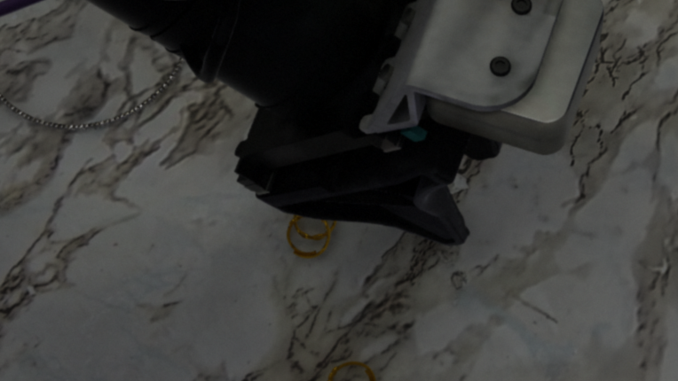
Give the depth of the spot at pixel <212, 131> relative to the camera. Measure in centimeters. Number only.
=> 62.8
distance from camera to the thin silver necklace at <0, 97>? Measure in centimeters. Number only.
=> 64.6
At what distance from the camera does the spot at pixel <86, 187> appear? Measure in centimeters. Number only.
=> 62.6
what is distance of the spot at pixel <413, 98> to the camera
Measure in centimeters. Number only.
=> 38.6
